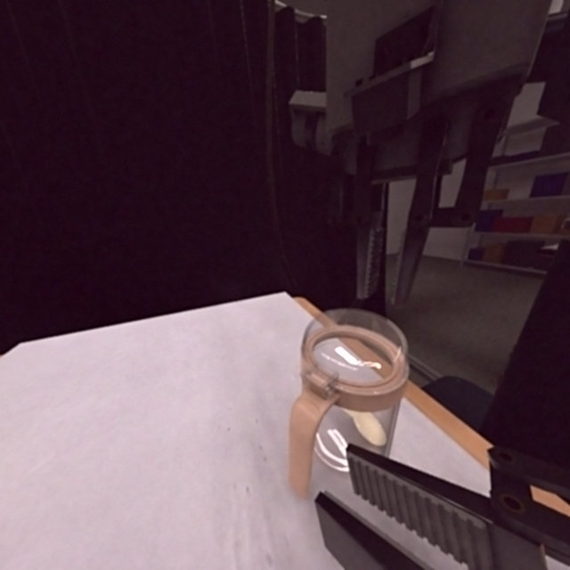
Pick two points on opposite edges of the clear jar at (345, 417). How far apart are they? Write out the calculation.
True size ≈ 13.0 cm
Endpoints: (336, 476), (363, 310)
Size in pixels = √((363 − 336)² + (476 − 310)²) = 168 px
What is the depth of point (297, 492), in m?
0.129
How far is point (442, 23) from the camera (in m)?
0.086
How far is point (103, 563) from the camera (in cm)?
12.0
